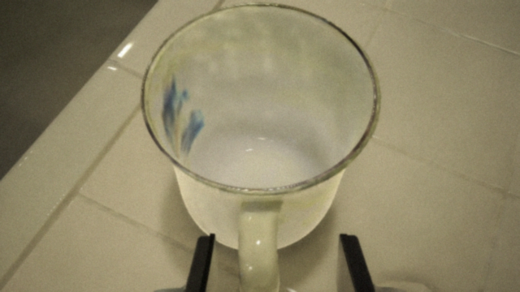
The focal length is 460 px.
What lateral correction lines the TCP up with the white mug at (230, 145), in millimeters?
24mm to the left.
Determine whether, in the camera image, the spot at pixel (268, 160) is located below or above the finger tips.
Above.
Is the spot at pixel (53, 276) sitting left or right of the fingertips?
Left.
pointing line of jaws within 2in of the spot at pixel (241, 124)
Yes.
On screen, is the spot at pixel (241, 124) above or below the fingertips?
Above.
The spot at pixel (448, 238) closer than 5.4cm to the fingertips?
No.
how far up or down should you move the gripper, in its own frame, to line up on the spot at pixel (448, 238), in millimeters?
40mm down.
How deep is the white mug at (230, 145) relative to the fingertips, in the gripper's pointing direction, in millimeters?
~103mm.
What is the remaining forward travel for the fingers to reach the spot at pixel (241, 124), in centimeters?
~10.5cm.
